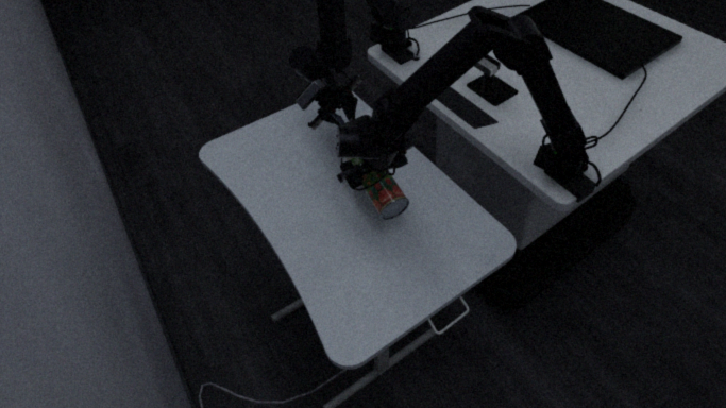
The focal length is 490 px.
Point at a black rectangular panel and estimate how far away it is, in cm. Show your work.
Pixel: (609, 41)
Edges: (535, 5), (654, 58)
Apparent size = √((654 - 535)² + (58 - 5)²) = 130 px
Real size ≈ 38.0 cm
Depth = focal length · real size / apparent size = 490 · 38.0 / 130 = 143.2 cm
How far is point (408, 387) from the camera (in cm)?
146.2
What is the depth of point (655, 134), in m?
1.127
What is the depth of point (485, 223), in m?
1.078
